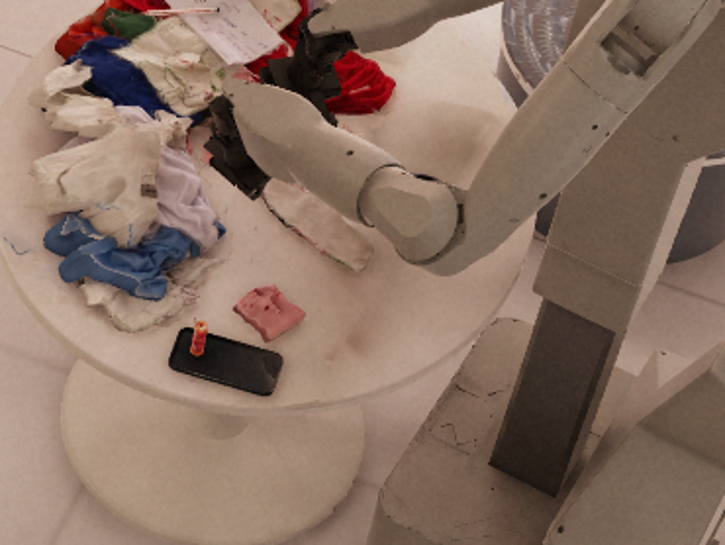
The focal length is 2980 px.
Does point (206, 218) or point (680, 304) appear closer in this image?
point (206, 218)

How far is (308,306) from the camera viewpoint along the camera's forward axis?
444.4cm

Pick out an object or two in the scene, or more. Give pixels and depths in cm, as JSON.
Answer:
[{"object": "cream cloth", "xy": [120, 193], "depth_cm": 437.9}, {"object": "white paper sheet", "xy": [247, 32], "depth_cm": 470.4}, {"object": "dark blue cloth", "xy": [116, 71], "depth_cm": 456.7}]

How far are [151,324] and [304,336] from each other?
8.96 inches

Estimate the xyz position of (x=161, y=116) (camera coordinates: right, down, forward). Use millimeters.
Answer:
(-304, -236, 4510)

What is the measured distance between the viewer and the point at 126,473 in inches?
195.26

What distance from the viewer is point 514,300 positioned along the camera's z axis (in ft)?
17.68

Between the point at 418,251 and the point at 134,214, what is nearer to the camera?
the point at 418,251

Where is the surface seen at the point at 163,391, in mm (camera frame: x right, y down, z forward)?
(-286, 171, 4296)

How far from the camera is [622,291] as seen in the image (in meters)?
4.40

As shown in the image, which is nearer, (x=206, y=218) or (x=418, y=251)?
(x=418, y=251)

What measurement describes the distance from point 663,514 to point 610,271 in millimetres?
450

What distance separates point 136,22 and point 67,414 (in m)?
0.74

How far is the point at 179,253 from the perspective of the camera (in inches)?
173.94

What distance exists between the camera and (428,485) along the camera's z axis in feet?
15.67

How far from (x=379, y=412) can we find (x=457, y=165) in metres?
0.65

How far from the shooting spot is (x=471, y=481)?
4.80m

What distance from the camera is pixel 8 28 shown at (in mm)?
5625
